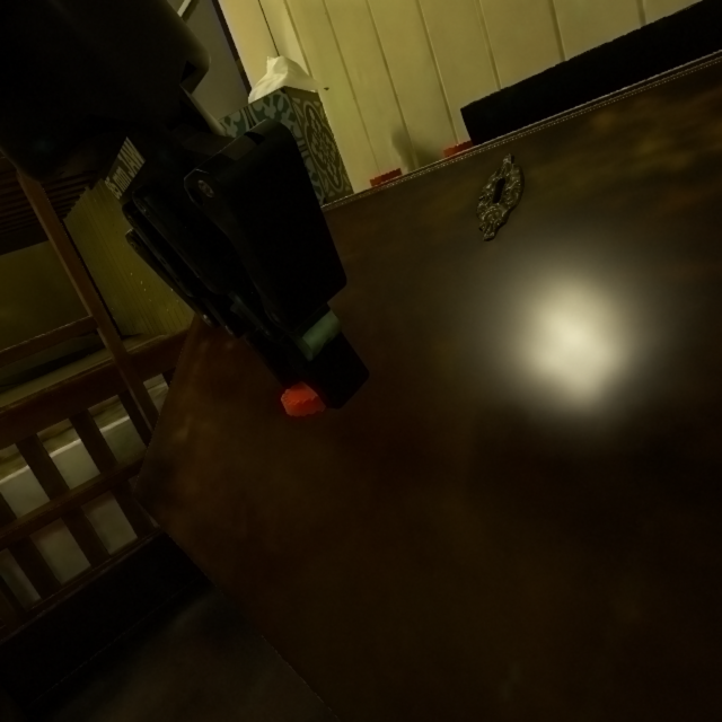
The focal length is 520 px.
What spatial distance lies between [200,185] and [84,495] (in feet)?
3.38

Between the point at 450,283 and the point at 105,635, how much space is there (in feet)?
1.85

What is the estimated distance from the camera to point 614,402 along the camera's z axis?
0.20 m

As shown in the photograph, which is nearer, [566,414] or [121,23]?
[121,23]

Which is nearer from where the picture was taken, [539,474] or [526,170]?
[539,474]

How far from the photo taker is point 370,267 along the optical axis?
37.5cm

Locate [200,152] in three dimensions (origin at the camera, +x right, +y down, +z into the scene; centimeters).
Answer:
(-4.5, -5.8, 14.4)

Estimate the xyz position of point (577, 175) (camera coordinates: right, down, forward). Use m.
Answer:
(0.107, -0.092, 0.254)

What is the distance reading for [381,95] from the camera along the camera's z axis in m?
0.75

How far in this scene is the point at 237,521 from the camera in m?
0.41

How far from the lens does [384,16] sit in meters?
0.69

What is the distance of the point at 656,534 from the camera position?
17.8 centimetres

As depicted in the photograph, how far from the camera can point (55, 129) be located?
146 millimetres

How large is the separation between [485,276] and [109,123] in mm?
193

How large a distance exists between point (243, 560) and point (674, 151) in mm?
363

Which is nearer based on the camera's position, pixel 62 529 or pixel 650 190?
pixel 650 190

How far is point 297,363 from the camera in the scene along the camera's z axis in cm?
19.9
